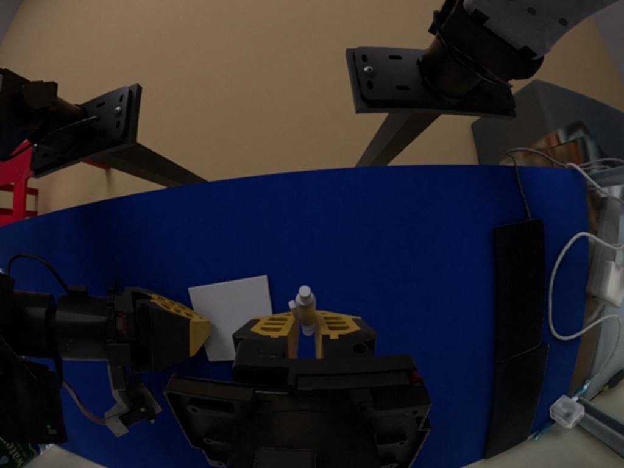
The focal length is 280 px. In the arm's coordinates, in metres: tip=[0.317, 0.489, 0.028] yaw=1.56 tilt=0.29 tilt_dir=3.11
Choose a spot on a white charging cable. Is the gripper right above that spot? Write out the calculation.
White charging cable: at (615, 248)
Going straight down, the gripper lands at: (307, 318)
Gap right in the image: about 0.404 m
Gap up in the image: about 0.041 m
Image right, in the arm's axes = (cos(yaw), sin(yaw)) = (cos(1.56), sin(1.56)) = (0.011, 1.000)
Image up, in the arm's axes = (-sin(yaw), cos(yaw)) = (-1.000, 0.011)
Move = gap right * image right + gap up * image up = 0.404 * (0.011, 1.000) + 0.041 * (-1.000, 0.011) = (-0.037, 0.404) m
Goal = tip + move = (0.317, 0.489) + (-0.037, 0.404) = (0.280, 0.893) m
Length of the move = sqrt((-0.037)^2 + 0.404^2) = 0.406 m
Lined up (within 0.02 m)? 0.406 >= 0.02, so no
